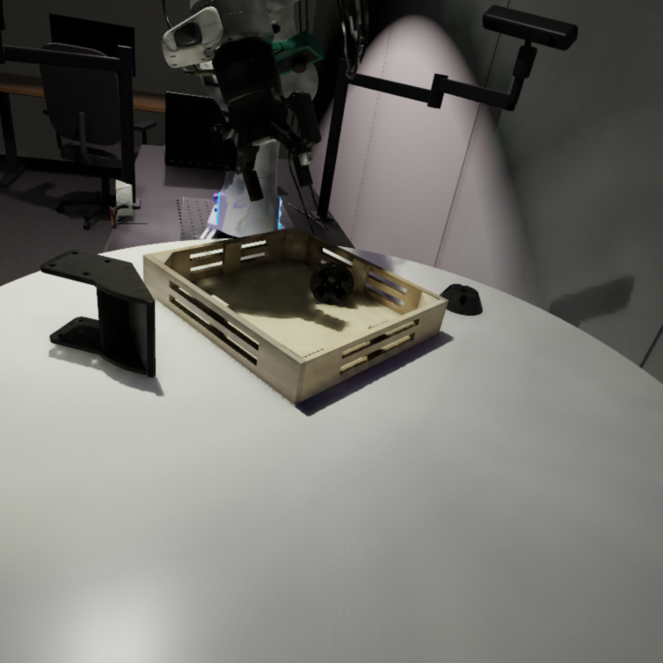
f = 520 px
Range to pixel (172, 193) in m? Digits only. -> 1.535
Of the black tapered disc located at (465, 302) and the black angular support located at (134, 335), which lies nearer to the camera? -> black angular support
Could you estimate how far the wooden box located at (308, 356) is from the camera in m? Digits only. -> 0.528
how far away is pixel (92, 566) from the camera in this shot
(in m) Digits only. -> 0.353
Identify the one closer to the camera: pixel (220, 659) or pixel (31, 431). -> pixel (220, 659)
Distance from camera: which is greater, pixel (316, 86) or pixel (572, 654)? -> pixel (316, 86)
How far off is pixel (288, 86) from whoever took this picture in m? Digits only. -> 1.081
